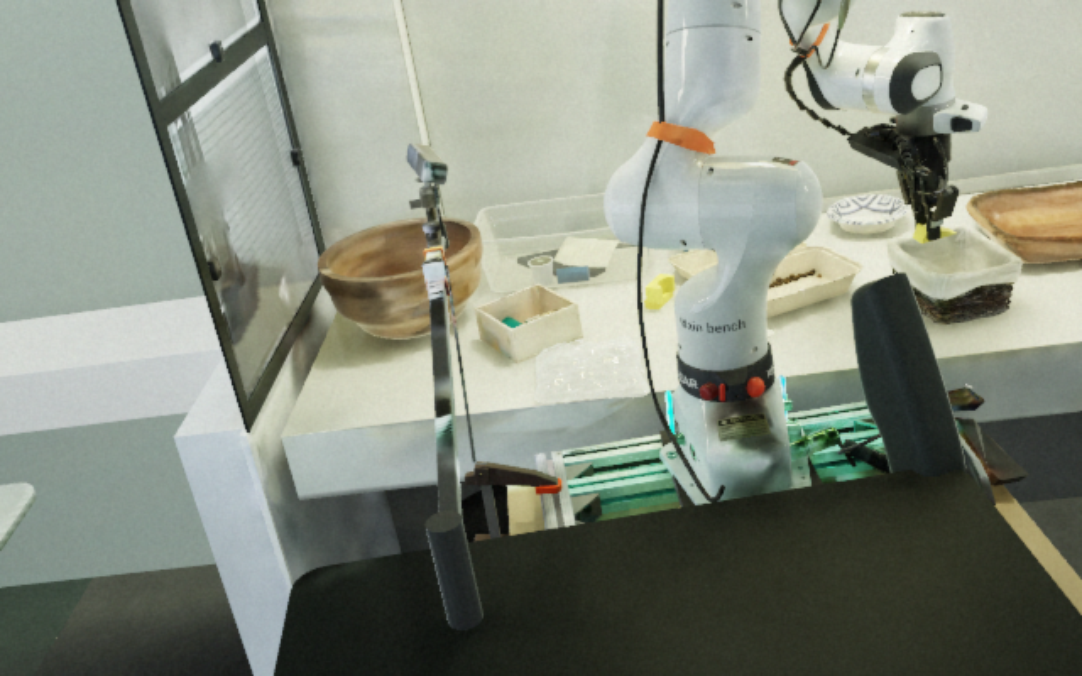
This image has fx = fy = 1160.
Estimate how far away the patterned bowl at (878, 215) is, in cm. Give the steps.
Real span: about 14.4 cm
Edges: (827, 213), (905, 213)
Span in pixels = 905 - 827 = 78 px
Distance = focal length * real span / span in pixels = 1160 * 14.4 / 78 = 214.2 cm
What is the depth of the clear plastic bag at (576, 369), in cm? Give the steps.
Real span: about 16.7 cm
Edges: (536, 373), (640, 365)
Span in pixels = sqrt((640 - 536)^2 + (373 - 365)^2) = 104 px
Distance = focal length * real span / span in pixels = 1160 * 16.7 / 104 = 186.3 cm
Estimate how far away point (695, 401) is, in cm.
141.9
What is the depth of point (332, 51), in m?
2.222
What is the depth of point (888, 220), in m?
2.154
